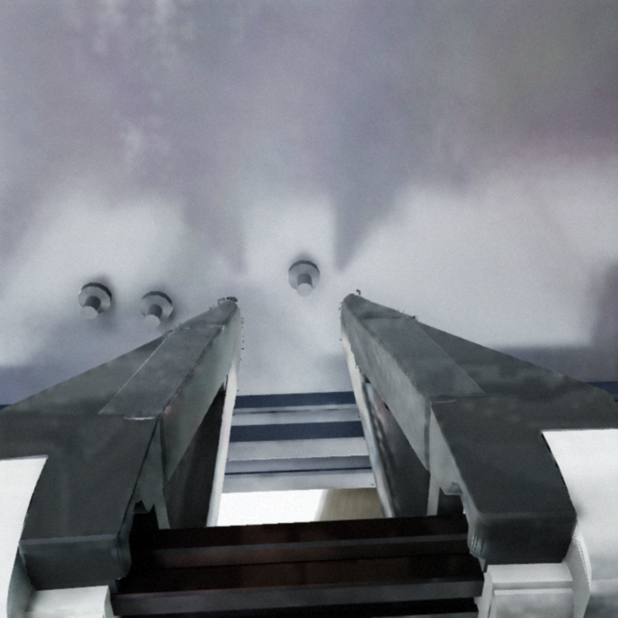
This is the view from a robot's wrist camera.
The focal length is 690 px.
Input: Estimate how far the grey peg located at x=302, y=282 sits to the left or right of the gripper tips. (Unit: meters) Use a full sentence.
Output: The lateral move that lines the hand up with the grey peg located at x=302, y=282 is 0.003 metres to the right.
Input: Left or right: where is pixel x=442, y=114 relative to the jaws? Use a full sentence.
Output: Compared with the jaws, pixel x=442, y=114 is off to the right.
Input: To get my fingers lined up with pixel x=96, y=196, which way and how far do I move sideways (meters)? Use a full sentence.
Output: The side offset from the fingertips to pixel x=96, y=196 works out to 0.046 metres to the left.
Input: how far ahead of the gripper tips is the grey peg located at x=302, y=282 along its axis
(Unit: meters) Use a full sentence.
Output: The fingertips would come level with the grey peg located at x=302, y=282 after a forward move of 0.014 metres.
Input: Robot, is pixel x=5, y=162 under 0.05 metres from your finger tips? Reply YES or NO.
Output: NO.
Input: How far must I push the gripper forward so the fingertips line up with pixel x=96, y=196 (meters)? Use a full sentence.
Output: For the fingertips to be even with pixel x=96, y=196, the arm must advance 0.022 metres.
